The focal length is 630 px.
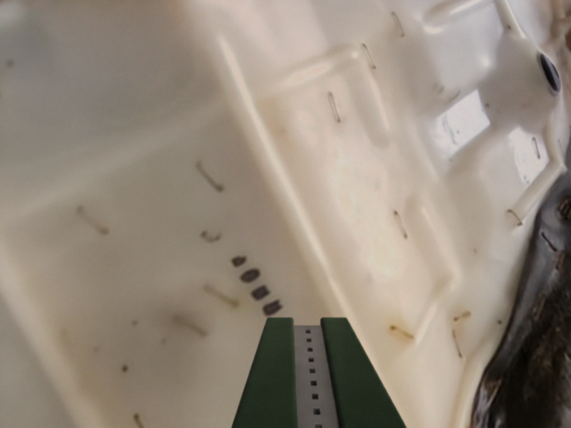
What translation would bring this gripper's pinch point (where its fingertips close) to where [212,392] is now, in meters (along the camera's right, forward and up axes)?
(-0.022, 0.049, -0.015)

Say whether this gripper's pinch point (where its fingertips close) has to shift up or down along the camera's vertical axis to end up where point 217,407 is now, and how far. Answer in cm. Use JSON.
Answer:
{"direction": "down", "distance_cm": 1.9}

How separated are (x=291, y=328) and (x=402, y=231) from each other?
9.2 centimetres

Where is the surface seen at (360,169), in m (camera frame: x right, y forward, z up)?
(0.021, 0.178, 0.013)

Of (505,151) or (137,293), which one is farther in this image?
(505,151)

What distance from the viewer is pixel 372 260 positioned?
0.555ft

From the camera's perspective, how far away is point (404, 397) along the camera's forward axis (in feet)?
0.530

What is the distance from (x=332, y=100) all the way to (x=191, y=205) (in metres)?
0.051

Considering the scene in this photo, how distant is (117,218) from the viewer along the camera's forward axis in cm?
15.1

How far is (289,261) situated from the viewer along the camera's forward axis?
6.00 inches

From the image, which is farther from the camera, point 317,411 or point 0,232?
point 0,232

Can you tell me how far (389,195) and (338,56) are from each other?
44mm

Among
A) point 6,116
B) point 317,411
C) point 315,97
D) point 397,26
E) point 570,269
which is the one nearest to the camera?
point 317,411

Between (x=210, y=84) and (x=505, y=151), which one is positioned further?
(x=505, y=151)

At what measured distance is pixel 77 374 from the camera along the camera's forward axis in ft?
0.496

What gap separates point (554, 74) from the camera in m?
0.253

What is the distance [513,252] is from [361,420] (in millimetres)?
174

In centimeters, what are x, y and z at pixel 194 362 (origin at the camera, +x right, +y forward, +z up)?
(-2.3, 15.6, -3.7)

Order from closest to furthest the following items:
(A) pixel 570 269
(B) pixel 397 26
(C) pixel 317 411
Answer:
(C) pixel 317 411 < (B) pixel 397 26 < (A) pixel 570 269

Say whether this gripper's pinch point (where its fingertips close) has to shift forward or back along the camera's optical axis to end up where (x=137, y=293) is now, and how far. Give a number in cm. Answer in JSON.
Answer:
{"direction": "forward", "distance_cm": 4.4}

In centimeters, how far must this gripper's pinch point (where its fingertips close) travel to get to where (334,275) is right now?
4.9

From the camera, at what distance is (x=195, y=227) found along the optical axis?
15.3cm

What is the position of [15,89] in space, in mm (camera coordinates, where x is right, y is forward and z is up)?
(-59, 138, 27)

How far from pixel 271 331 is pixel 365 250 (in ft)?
0.232

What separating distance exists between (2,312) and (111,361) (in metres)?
0.028

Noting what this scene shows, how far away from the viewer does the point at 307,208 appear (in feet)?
0.505

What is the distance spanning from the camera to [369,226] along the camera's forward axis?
17.3cm
